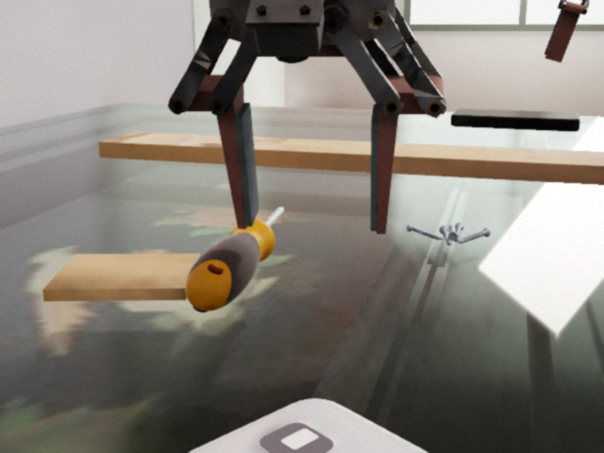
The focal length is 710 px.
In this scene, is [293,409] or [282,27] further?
[282,27]

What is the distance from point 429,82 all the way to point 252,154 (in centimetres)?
9.8

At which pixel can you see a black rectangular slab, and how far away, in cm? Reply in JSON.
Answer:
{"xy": [468, 117], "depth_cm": 101.2}

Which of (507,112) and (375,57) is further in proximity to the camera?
(507,112)

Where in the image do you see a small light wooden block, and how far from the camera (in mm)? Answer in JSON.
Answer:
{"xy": [94, 285], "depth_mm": 393}

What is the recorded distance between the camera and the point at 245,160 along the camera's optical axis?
1.115 feet

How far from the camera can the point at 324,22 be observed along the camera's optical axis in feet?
0.961

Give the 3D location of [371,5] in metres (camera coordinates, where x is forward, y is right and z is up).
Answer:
(0.292, 0.029, 0.091)

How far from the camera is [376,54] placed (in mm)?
326

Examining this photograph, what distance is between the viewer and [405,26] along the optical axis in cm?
31.7

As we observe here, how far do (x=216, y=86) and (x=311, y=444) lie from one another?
0.562 feet

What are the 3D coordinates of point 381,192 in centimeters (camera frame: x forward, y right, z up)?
(33.7, 3.8, 1.6)

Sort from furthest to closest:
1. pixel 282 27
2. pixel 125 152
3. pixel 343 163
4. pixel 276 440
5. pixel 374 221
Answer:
pixel 125 152, pixel 343 163, pixel 374 221, pixel 282 27, pixel 276 440

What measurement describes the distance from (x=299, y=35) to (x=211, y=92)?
0.073m

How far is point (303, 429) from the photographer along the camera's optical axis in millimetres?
213

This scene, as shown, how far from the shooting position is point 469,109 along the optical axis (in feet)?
3.528

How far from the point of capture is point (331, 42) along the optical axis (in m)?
0.303

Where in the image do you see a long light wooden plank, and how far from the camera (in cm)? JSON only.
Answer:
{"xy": [514, 163], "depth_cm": 67.6}

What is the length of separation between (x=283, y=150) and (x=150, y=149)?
15.3cm

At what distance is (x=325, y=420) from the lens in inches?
8.60
